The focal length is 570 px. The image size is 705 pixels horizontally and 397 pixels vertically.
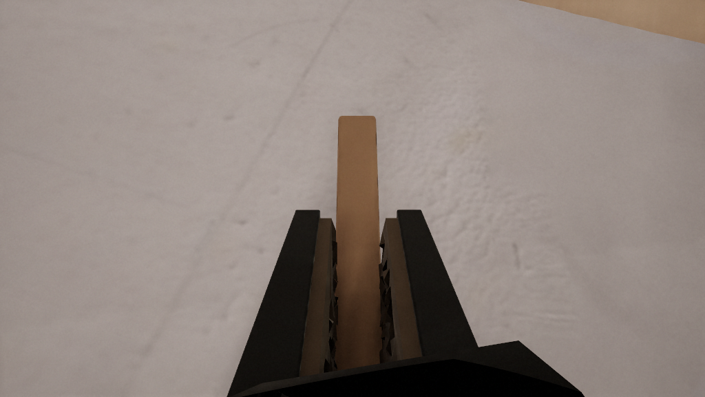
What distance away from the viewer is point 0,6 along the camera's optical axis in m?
0.206

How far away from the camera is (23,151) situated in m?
0.171

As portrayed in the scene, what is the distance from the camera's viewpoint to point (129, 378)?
13.4 centimetres

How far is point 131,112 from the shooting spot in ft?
0.588

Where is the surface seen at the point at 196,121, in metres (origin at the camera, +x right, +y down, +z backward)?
(-0.049, -0.024, -0.177)

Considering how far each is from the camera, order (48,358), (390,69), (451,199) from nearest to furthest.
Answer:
(48,358), (451,199), (390,69)

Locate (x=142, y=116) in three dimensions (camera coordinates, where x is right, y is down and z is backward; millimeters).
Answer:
(-66, -26, -178)

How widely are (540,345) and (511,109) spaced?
76 mm

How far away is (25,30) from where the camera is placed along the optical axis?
199mm

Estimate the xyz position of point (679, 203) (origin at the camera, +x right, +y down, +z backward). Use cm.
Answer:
(9.3, 0.1, -16.1)

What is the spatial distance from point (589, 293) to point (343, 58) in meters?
0.107

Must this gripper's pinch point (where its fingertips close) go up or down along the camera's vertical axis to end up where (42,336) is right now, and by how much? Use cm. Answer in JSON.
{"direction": "down", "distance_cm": 2.0}

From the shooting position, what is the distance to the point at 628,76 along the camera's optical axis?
7.41 inches

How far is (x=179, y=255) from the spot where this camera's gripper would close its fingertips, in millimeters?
71

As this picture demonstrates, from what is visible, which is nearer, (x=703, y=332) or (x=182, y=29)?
(x=703, y=332)

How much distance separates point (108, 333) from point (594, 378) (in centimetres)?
11.8

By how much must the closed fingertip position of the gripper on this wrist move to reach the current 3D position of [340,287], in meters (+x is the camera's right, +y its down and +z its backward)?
(-0.003, 0.002, -0.002)

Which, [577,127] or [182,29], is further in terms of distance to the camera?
[182,29]

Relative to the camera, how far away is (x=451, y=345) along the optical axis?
0.202ft

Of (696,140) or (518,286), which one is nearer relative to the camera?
(518,286)

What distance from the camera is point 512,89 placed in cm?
18.5

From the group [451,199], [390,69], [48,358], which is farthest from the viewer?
[390,69]

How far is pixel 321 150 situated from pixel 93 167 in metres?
0.067

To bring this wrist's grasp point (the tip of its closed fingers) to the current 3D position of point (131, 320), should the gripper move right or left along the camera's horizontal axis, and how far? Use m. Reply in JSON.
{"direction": "left", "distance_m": 0.056}

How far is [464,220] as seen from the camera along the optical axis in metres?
0.158

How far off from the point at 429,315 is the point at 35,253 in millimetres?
127
